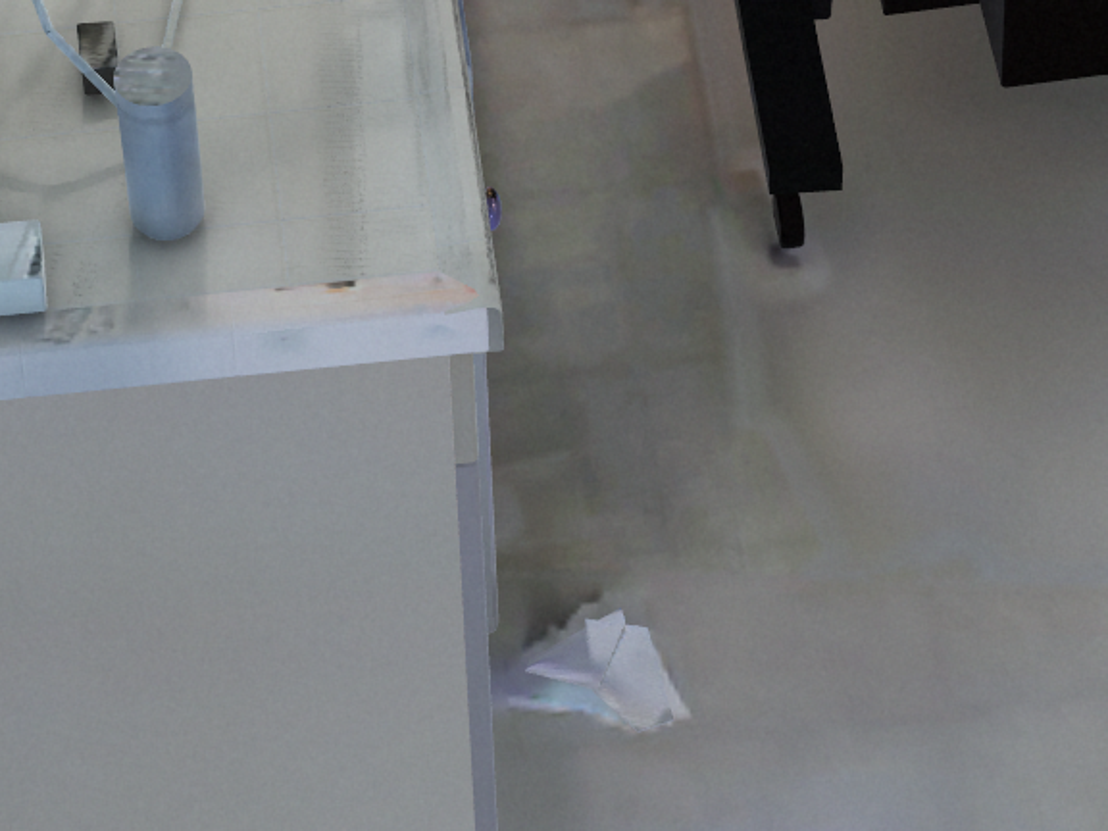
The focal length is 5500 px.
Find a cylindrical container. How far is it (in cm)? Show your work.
Position in the image: (170, 120)
Edge pixels: (123, 148), (197, 138)
Apparent span = sqrt((197 - 123)**2 + (148 - 138)**2) = 75 px
Real span ~ 5.5 cm
Depth = focal length * real span / apparent span = 5500 * 5.5 / 75 = 403.3 cm
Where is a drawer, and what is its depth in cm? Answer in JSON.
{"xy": [462, 431], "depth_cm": 419.4}
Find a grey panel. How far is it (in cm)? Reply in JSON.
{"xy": [472, 620], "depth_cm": 437.5}
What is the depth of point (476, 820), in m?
4.58
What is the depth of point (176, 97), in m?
4.00
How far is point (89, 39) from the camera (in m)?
4.21
